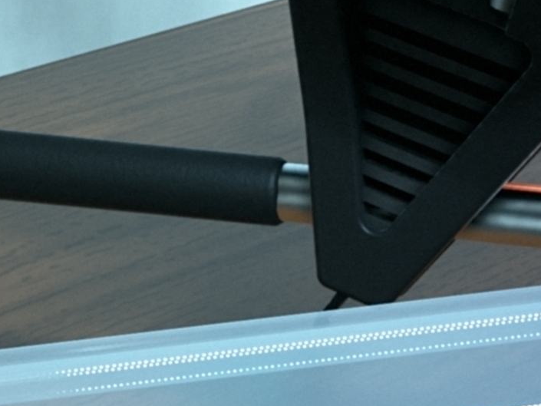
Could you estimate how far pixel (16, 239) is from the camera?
About 48.1 centimeters.
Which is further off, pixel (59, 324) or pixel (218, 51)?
Pixel (218, 51).
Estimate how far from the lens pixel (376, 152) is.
About 30.6 centimeters.
